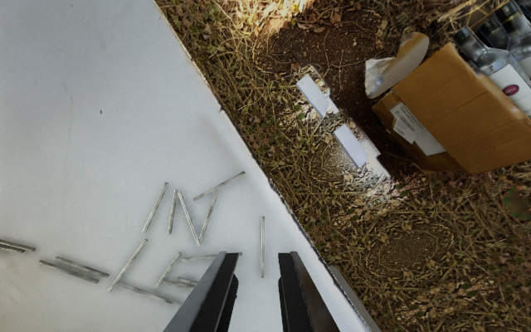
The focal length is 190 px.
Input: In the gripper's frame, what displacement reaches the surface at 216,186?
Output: Left: 0.034 meters, then up: 0.049 meters, then forward: 0.032 meters.
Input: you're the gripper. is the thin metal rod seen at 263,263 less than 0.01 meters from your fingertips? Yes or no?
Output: No.
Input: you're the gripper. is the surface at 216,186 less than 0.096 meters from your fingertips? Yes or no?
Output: Yes.
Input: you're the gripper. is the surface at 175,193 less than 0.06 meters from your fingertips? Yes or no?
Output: No.
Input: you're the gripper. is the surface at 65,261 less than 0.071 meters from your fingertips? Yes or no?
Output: No.
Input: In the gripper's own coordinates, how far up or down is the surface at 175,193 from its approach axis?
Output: Up: 0.043 meters.
